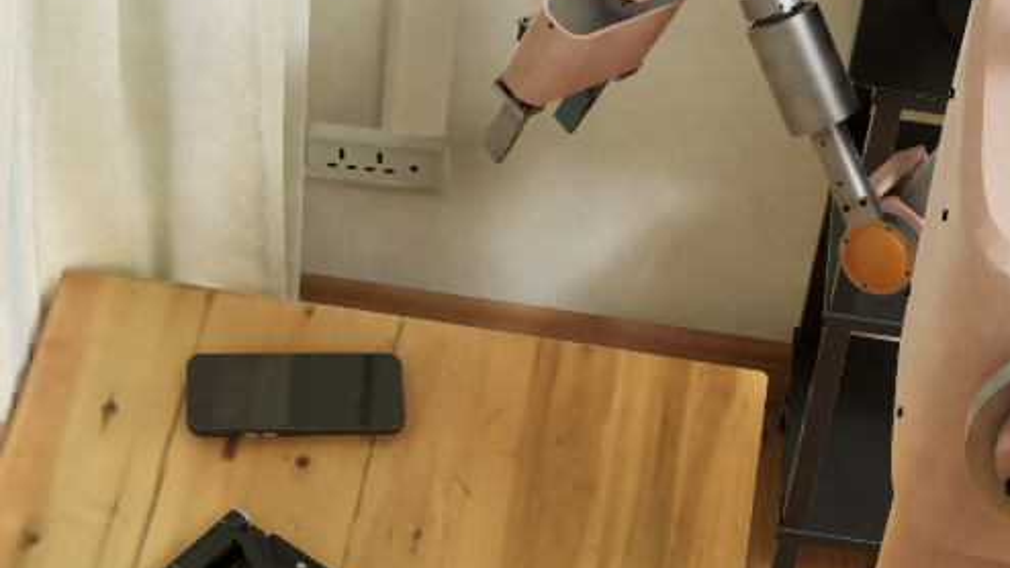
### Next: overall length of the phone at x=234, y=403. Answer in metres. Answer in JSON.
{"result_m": 0.17}

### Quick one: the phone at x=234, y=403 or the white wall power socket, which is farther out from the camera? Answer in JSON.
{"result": "white wall power socket"}

